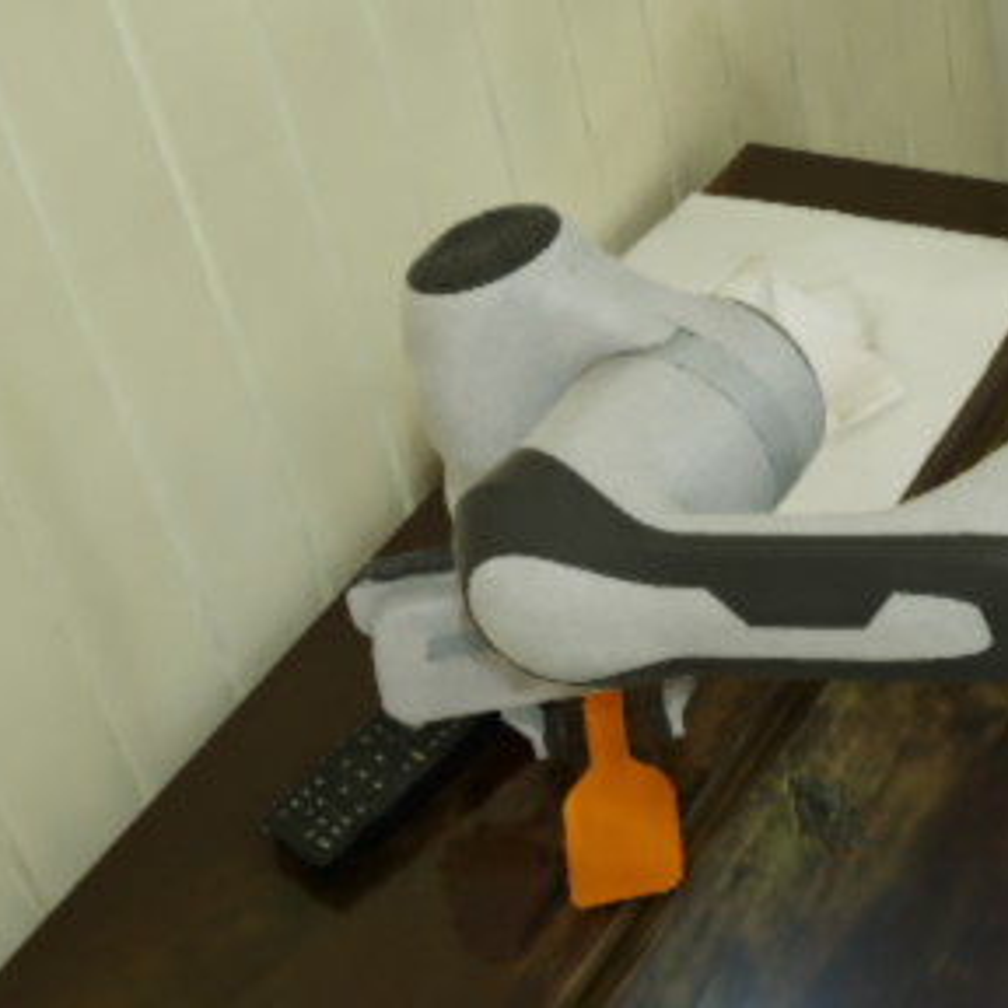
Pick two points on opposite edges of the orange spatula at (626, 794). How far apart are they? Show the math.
True size ≈ 5.3 cm
Edges: (563, 802), (671, 790)
Size in pixels = √((671 − 563)² + (802 − 790)²) = 109 px
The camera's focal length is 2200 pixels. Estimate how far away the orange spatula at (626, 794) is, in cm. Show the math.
Depth = focal length × true size ÷ size in pixels = 2200 × 5.3 ÷ 109 = 107.0 cm
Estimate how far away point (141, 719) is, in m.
1.15
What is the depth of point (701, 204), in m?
1.46
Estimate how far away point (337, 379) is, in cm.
123.2
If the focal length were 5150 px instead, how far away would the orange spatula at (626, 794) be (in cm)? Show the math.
Depth = focal length × true size ÷ size in pixels = 5150 × 5.3 ÷ 109 = 250.4 cm
